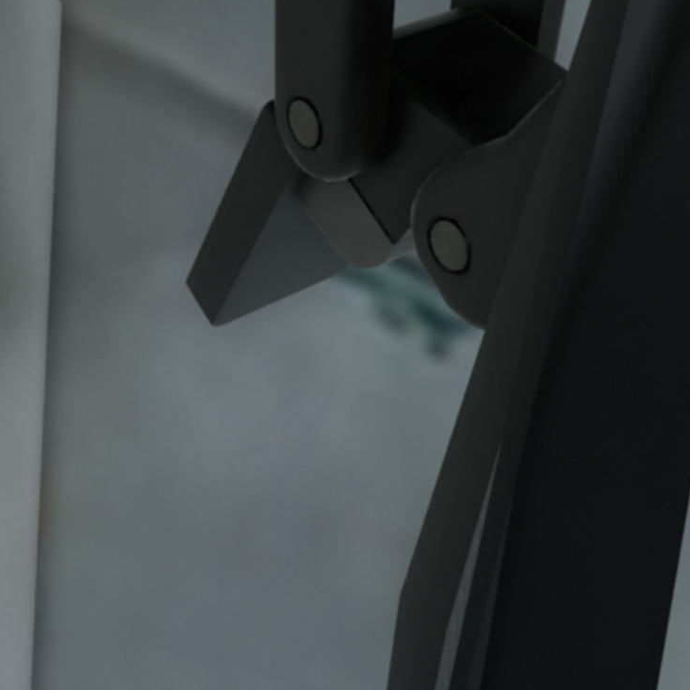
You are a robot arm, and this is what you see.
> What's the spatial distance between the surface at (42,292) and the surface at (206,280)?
Estimated: 0.051 m.
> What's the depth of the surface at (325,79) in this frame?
Estimated at 0.098 m.
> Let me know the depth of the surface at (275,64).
Somewhere near 0.103 m.
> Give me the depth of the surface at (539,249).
The surface at (539,249) sits about 0.034 m away.
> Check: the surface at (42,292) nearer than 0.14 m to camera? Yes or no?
no
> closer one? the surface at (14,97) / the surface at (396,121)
Looks like the surface at (396,121).
